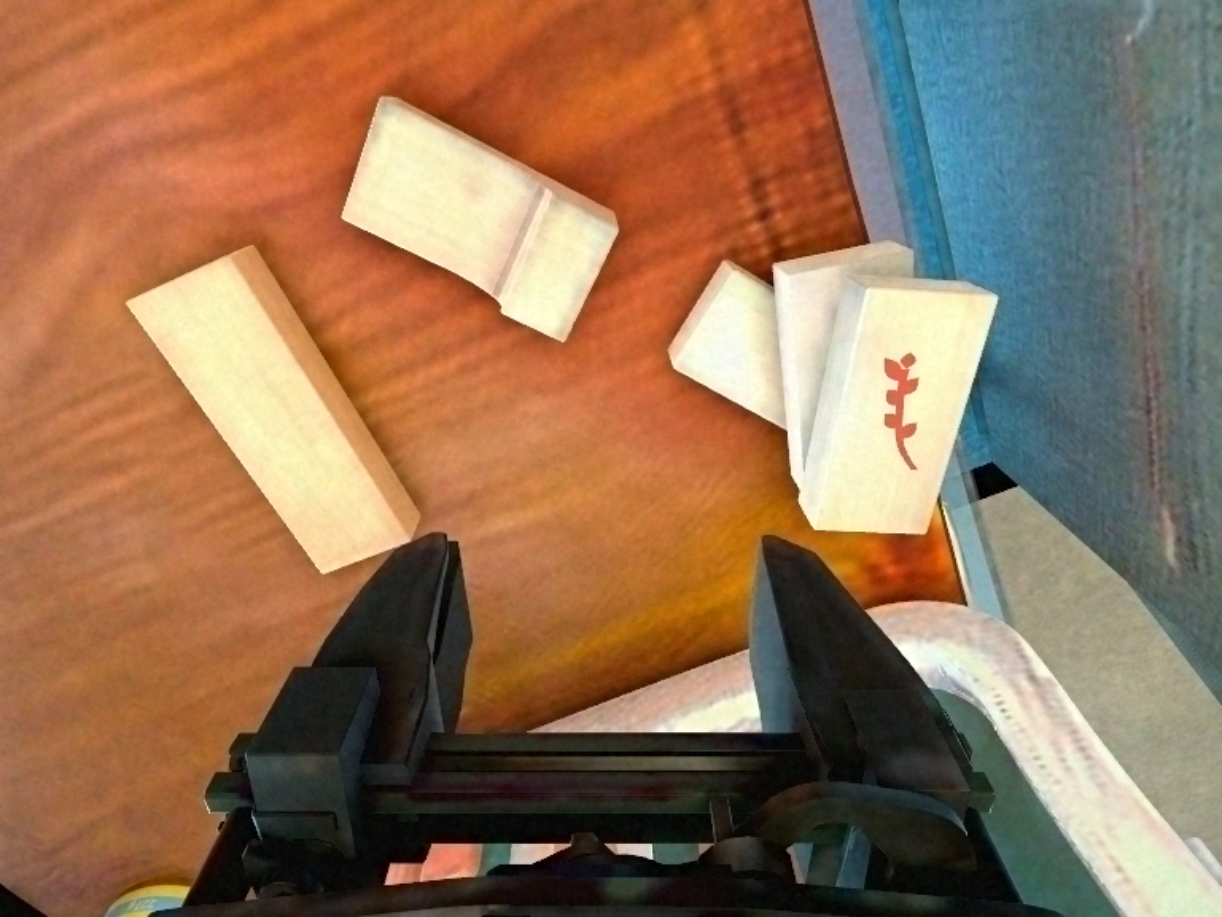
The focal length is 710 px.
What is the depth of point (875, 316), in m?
0.153
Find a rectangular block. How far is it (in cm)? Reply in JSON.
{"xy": [863, 486], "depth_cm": 17.1}
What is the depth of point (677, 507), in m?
0.224
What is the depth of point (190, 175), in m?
0.177
